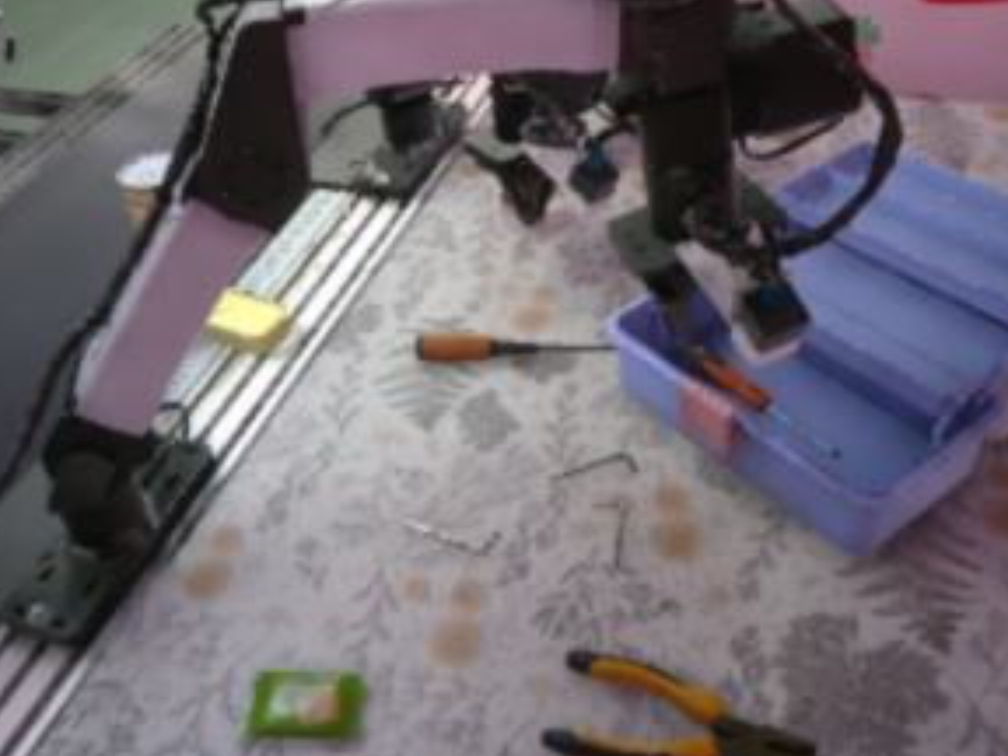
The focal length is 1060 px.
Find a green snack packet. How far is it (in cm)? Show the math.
Pixel: (285, 701)
Endpoints: (248, 703), (359, 707)
Size in the image = sqrt((359 - 248)^2 + (707 - 703)^2) = 111 px
Real size ≈ 7.6 cm
Distance from the camera = focal length * real size / size in the image = 1060 * 7.6 / 111 = 72.6 cm
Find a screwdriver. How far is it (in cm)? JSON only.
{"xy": [463, 344], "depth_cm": 95.2}
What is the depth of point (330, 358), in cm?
99.5
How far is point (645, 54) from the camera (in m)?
0.581
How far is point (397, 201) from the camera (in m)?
1.193
